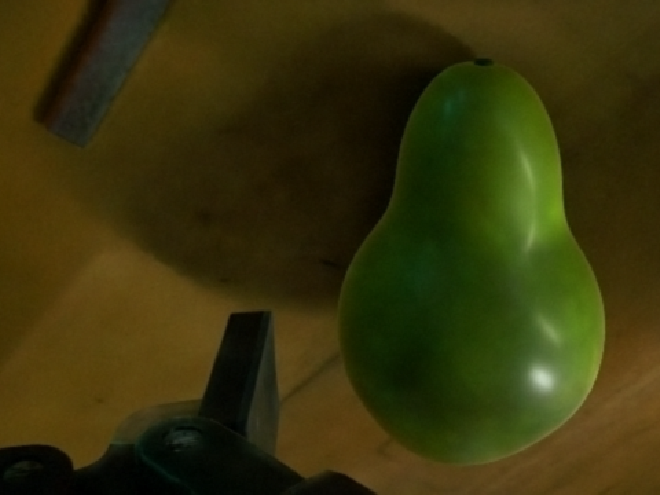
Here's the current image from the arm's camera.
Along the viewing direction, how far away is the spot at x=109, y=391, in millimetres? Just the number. 280
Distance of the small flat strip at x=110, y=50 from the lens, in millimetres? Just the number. 202
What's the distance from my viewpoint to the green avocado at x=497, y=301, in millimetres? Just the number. 189
